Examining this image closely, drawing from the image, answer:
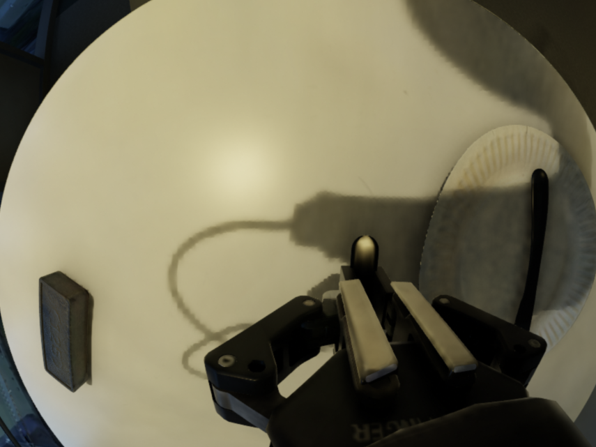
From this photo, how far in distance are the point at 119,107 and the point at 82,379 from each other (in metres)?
0.279

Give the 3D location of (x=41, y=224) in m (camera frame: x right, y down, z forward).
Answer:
(-0.266, -0.003, 0.204)

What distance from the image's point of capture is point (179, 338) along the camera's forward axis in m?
0.207

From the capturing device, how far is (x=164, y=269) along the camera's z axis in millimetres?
201

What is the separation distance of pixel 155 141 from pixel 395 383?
0.707ft

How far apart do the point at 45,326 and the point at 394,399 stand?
311 millimetres

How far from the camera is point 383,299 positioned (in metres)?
0.131

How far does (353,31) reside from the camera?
17.7 cm

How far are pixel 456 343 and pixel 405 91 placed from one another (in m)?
0.177

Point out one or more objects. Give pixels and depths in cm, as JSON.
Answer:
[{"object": "dark grey block", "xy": [70, 302], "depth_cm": 17.9}, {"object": "knife", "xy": [537, 212], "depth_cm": 17.5}]

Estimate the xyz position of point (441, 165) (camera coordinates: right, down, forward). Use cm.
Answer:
(10.6, -4.4, 18.5)

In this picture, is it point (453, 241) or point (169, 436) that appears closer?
point (453, 241)

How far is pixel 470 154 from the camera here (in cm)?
16.4

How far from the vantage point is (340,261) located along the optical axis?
0.195m

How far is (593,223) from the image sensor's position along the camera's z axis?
0.541 feet

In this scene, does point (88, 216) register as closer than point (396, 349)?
No

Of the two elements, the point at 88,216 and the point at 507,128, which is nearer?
the point at 507,128

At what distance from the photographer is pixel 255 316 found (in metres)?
0.202
